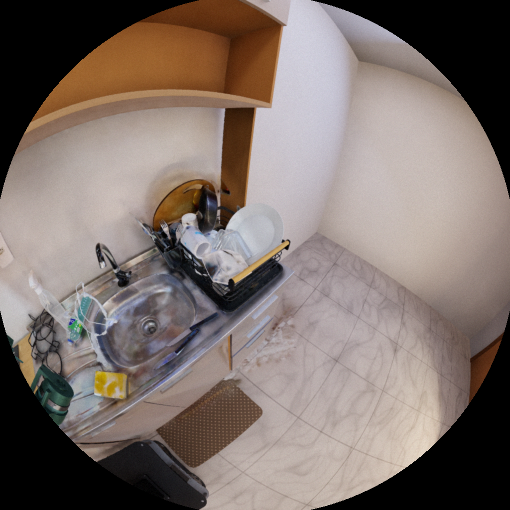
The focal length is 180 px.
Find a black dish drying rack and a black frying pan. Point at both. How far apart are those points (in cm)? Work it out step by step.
Black dish drying rack: pixel (169, 256), depth ≈ 58.1 cm
Black frying pan: pixel (211, 202), depth ≈ 57.9 cm
Gap in the image plane ≈ 23.6 cm
Depth gap = 58.1 - 57.9 = 0.2 cm
Total distance = √(gap in the image plane² + depth gap²) = √(23.6² + 0.2²) = 23.6 cm
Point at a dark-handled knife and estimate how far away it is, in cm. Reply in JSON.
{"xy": [180, 348], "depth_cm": 44.7}
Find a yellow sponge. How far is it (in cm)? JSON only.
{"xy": [106, 384], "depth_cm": 28.7}
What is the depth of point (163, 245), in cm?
58.5
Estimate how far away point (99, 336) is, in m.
0.42
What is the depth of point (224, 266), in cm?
49.9
